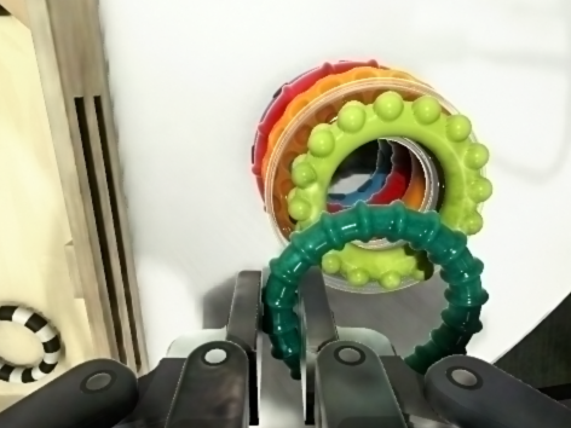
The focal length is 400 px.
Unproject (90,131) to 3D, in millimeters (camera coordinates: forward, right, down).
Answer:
(203, -98, -41)

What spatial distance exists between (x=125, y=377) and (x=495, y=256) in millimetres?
256

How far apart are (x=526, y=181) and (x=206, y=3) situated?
0.21m

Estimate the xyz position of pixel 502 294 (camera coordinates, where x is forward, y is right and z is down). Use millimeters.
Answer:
(273, 146, 55)

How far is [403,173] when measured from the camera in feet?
0.64

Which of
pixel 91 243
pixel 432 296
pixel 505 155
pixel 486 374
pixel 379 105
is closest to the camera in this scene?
pixel 486 374

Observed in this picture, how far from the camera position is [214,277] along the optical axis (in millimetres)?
266

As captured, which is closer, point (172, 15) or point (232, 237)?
point (172, 15)

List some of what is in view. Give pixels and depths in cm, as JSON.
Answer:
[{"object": "lime green ring", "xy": [371, 125], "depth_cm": 12.8}]

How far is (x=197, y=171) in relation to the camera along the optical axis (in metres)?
0.24

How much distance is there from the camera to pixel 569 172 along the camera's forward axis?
0.25 meters

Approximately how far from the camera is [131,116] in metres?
0.23

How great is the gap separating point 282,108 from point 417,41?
0.311 ft

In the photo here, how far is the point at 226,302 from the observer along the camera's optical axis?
10.69 inches

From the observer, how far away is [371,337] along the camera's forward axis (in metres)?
0.09

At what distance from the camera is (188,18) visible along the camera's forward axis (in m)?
0.22

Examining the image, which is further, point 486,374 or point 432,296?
point 432,296

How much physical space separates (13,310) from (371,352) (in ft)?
0.89
